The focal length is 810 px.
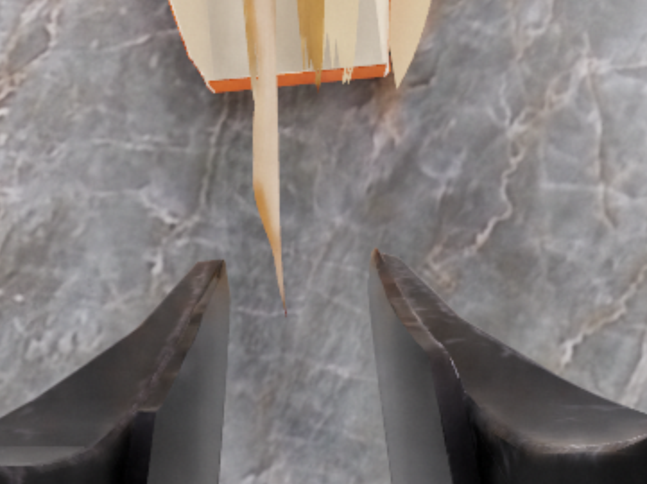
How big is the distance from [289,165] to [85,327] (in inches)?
2.75

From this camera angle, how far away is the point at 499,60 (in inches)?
8.82

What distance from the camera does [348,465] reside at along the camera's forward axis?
0.710 feet

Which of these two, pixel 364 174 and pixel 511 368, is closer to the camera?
pixel 511 368

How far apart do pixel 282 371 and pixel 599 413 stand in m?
0.148

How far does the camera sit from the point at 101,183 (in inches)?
8.65

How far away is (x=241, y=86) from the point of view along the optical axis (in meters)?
0.217

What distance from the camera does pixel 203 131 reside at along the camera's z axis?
221 mm

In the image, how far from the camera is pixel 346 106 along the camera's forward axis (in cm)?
22.2

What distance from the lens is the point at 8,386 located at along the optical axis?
8.50 inches

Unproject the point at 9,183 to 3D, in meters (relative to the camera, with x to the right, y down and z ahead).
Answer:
(-0.086, -0.016, 0.219)

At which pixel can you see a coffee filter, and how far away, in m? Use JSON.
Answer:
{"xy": [262, 196], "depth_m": 0.137}

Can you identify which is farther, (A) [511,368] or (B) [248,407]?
(B) [248,407]

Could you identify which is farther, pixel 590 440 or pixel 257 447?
pixel 257 447

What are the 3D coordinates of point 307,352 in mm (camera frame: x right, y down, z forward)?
(-4, 29, 218)

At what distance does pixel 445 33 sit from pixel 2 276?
13.8 centimetres

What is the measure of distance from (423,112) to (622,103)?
2.18 inches

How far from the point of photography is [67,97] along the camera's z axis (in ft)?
0.725
